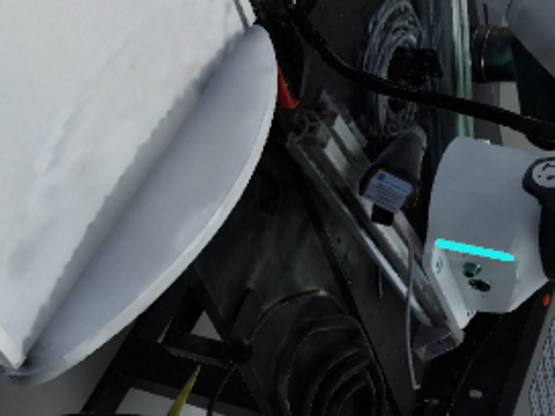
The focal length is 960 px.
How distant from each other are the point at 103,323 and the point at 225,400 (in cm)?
126.0

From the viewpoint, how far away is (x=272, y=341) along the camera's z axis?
898mm

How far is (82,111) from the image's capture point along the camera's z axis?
0.450 m

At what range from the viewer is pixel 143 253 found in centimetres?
45.9

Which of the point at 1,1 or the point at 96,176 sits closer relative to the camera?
the point at 1,1

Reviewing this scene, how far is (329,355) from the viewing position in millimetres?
971

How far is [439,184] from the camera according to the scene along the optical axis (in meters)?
1.004

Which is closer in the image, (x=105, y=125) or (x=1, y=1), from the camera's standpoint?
(x=1, y=1)

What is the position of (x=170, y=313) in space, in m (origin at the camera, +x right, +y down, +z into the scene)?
(-0.215, 0.211, 1.913)

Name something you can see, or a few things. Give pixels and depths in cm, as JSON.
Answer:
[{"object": "coiled grey cable", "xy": [378, 58], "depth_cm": 94.2}]

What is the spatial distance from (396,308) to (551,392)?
315 mm

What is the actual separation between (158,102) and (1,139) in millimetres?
113

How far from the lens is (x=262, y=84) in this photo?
1.717 feet

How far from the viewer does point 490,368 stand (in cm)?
120.4

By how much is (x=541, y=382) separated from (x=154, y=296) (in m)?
0.898

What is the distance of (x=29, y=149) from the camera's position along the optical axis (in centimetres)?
42.2

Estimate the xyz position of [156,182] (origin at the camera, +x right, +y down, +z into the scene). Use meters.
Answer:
(-0.063, -0.013, 0.493)
